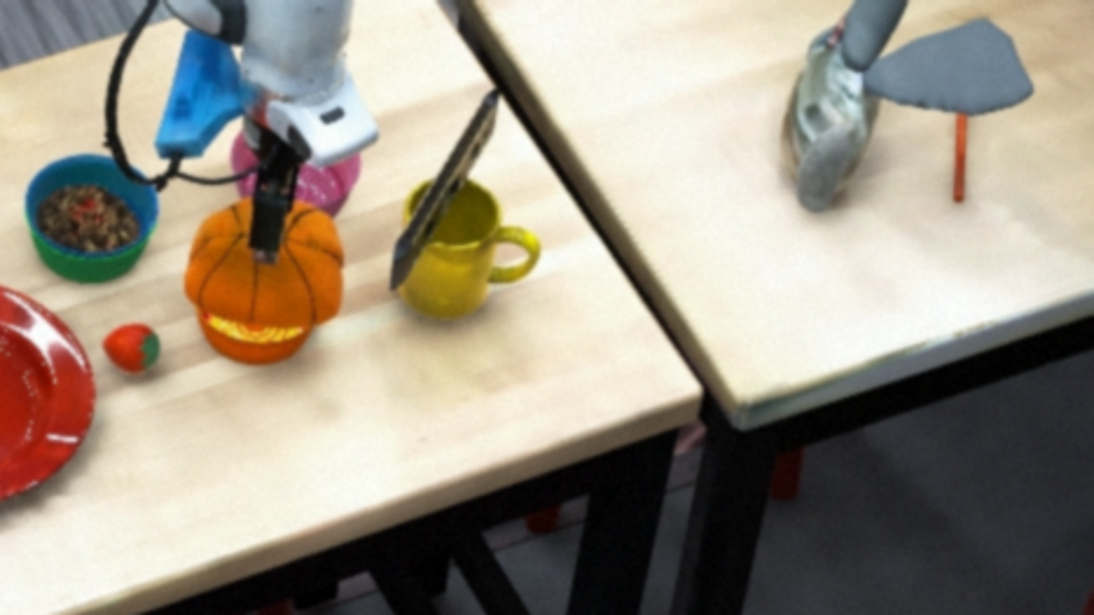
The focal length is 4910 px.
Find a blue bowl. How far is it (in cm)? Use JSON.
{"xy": [43, 188], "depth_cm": 441.2}
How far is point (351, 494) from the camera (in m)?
4.266
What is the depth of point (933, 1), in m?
4.705
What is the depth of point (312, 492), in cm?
426.4
